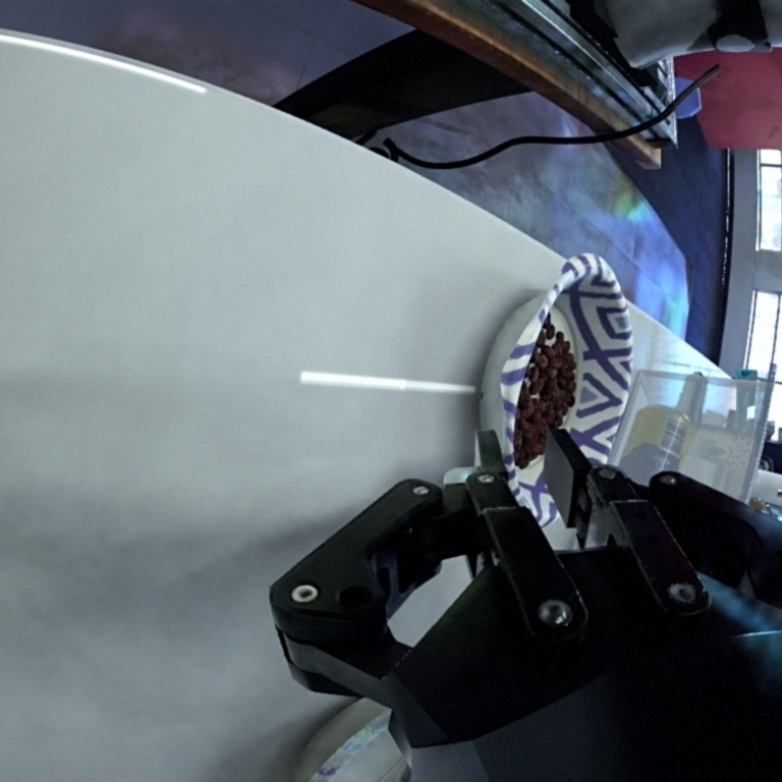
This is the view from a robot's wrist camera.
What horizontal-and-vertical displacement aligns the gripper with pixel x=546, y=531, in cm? 5.0 to the right and 11.7 down
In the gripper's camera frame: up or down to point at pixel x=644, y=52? up
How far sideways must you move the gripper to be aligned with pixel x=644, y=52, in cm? 16.4 to the right
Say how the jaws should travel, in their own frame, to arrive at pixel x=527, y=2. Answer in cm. 3.6 to the right, 26.7 up and 15.1 forward
